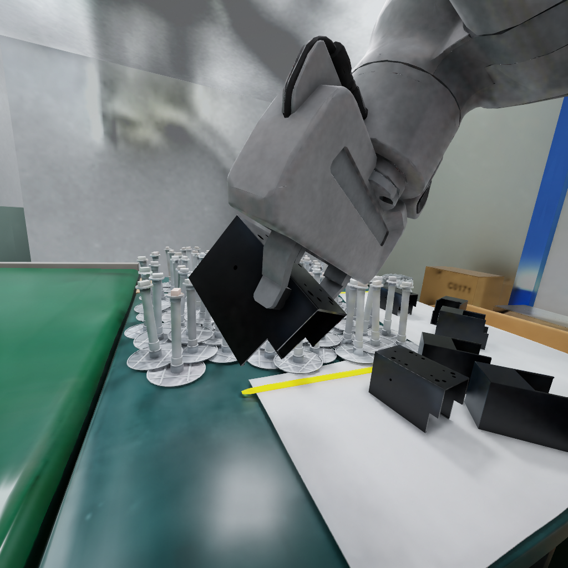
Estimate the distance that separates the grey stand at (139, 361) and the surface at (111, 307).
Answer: About 30.2 centimeters
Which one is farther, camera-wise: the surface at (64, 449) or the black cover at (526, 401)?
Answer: The black cover at (526, 401)
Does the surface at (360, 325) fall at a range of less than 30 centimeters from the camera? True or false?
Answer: False
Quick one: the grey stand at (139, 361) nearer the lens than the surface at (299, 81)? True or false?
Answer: False
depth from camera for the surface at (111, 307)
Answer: About 69.6 centimeters
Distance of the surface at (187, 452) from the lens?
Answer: About 30.6 centimeters
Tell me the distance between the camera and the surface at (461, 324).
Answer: About 65.6 centimeters
